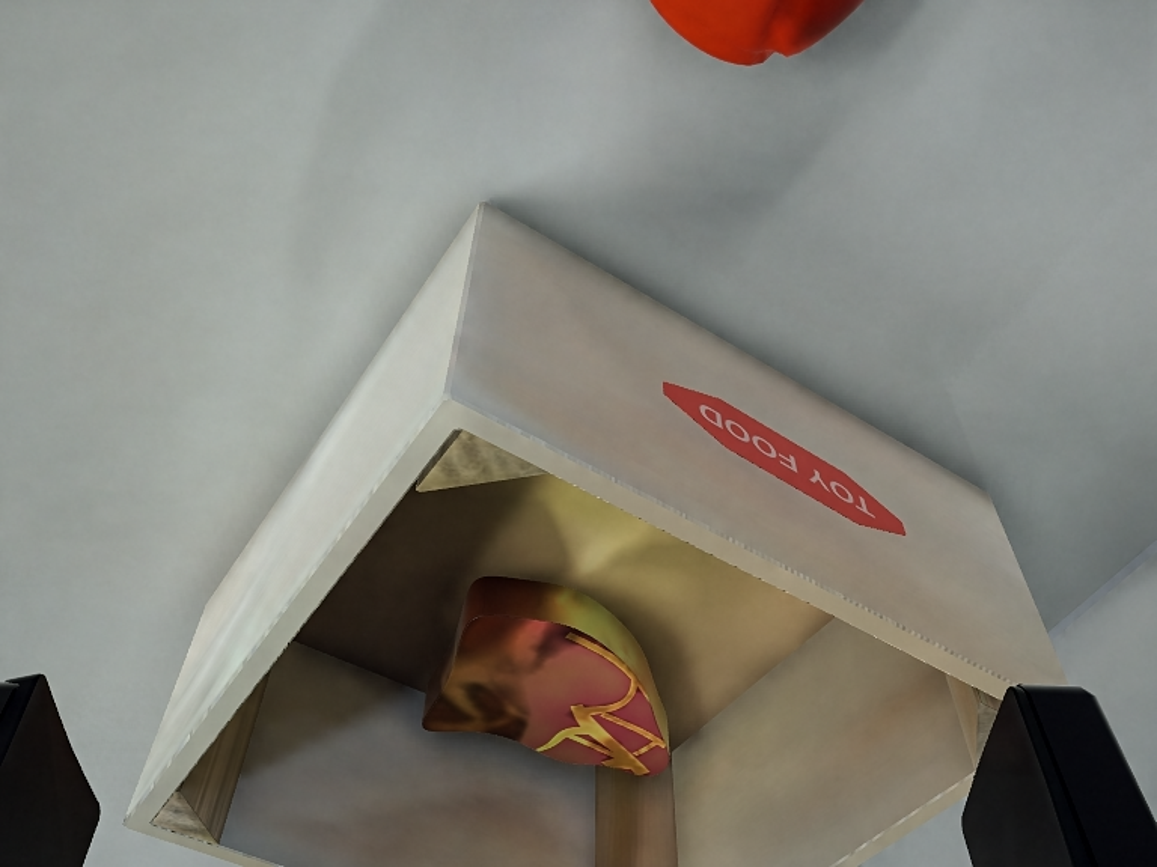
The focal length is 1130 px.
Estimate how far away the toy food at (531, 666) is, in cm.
28.0
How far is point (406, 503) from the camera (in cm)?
25.1
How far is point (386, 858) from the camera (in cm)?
25.3
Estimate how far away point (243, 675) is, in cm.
19.8
